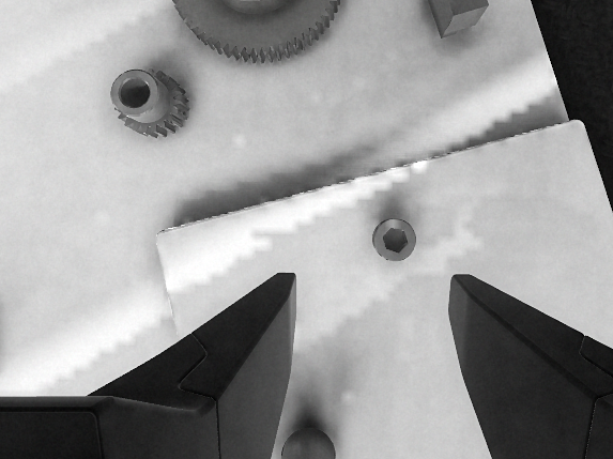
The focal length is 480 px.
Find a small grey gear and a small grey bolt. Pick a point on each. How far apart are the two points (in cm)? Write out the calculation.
Small grey gear: pixel (146, 92), depth: about 16.9 cm
Small grey bolt: pixel (389, 242), depth: about 14.9 cm
Difference across the image: about 9.8 cm
Depth difference = 16.9 - 14.9 = 2.0 cm
Distance = sqrt(difference across the image^2 + depth difference^2) = sqrt(9.8^2 + 2.0^2) = 10.0 cm
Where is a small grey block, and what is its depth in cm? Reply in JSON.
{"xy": [455, 12], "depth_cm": 15.5}
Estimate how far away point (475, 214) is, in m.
0.160
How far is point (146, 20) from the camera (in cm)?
17.9
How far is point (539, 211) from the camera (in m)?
0.161
